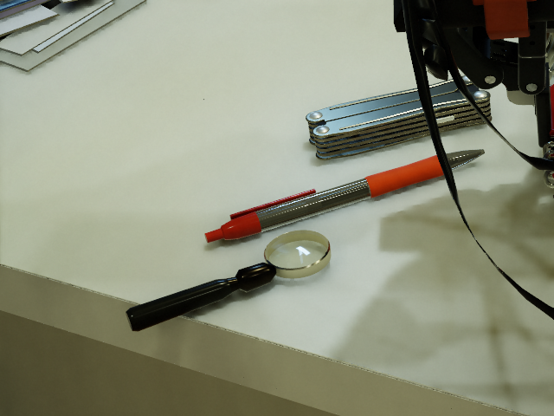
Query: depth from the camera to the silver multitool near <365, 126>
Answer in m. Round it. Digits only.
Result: 0.69
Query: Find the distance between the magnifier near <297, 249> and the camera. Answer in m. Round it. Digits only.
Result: 0.63
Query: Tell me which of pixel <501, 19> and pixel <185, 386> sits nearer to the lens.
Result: pixel <501, 19>
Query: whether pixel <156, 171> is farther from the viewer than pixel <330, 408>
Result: Yes
